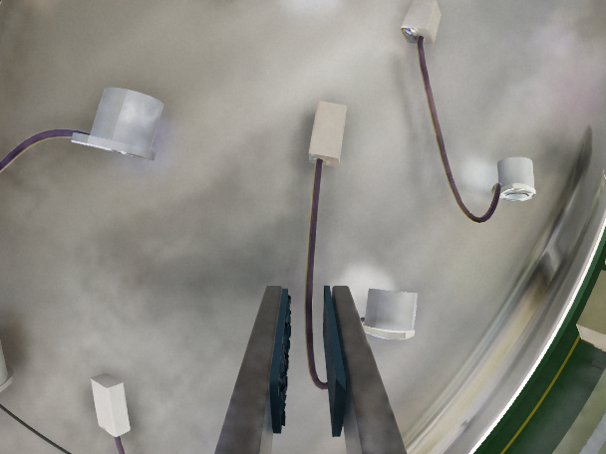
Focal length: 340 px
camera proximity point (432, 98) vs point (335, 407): Point (335, 407).
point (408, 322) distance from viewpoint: 14 centimeters.
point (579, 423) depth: 9 centimeters.
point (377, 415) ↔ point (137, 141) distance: 10 centimeters.
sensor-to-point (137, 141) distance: 10 centimeters.
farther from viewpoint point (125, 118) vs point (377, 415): Point (125, 118).
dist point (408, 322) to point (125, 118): 13 centimeters.
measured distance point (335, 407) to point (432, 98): 14 centimeters.
